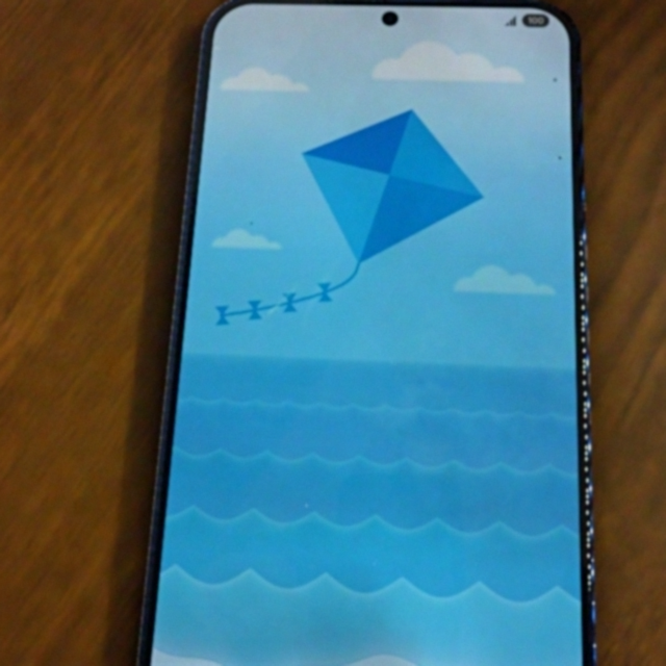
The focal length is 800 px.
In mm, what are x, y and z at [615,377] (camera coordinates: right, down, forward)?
(53, 8, 152)

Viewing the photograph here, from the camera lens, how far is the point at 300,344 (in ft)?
0.47

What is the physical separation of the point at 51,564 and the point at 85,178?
0.07 metres

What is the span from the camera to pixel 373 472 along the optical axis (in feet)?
0.46

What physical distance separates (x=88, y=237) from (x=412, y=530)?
85 mm

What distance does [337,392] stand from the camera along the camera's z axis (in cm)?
14.2

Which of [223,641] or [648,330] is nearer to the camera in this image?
[223,641]

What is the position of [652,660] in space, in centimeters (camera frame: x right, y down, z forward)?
(5.6, 5.7, 14.0)

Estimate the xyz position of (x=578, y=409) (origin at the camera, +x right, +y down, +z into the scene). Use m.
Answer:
(0.043, 0.013, 0.140)

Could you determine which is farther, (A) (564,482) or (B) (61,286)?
(B) (61,286)

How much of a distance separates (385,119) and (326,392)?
5.5 cm

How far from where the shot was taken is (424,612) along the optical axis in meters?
0.13

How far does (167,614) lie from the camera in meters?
0.14

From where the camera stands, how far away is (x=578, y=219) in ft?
0.49

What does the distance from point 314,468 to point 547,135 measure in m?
0.08

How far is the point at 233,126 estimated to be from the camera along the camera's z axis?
0.512 feet

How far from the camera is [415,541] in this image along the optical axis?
0.445 feet

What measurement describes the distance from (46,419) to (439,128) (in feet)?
0.30

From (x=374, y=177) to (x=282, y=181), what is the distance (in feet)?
0.06

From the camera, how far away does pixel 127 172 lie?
16.3cm

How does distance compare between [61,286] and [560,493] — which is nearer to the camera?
[560,493]
